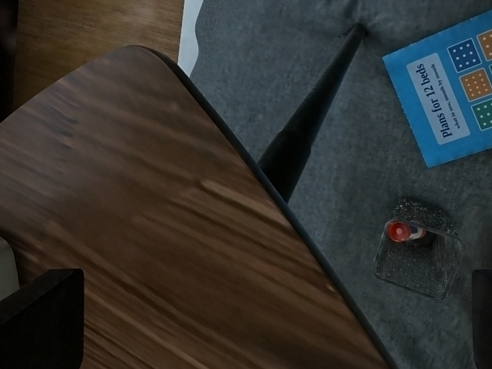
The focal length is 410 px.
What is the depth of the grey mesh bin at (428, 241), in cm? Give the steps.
Physical size ~ 12.9 cm
Edges: (405, 290), (435, 208)
Apparent size = sqrt((435 - 405)**2 + (290 - 208)**2) = 87 px
Depth = focal length * physical size / apparent size = 410 * 12.9 / 87 = 60.8 cm
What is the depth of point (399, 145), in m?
0.599
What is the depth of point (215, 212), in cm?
13.8
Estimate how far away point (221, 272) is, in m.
0.143
